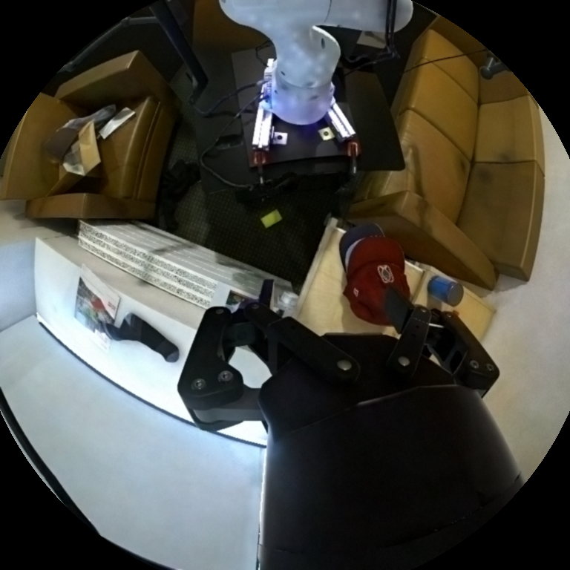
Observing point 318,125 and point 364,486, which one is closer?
point 364,486

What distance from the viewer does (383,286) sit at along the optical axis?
20.36 inches

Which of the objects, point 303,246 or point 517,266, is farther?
point 303,246

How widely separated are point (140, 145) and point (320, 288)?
3.665 feet

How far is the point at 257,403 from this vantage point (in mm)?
68

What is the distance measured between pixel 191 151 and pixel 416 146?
130.9 centimetres

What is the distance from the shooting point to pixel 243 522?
33.8 cm

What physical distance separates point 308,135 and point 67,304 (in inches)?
41.50

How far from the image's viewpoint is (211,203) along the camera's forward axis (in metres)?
1.219

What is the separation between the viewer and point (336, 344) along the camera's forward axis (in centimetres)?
8.9

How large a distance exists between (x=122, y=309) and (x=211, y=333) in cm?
68.7

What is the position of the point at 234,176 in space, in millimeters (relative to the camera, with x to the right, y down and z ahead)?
(-134, -291, 515)

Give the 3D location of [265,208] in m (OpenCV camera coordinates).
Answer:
(-0.119, -0.460, 1.240)

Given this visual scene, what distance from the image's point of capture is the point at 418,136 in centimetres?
71.9

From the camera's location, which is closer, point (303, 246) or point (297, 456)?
point (297, 456)

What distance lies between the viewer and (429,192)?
2.588ft

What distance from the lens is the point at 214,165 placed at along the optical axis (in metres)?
0.504
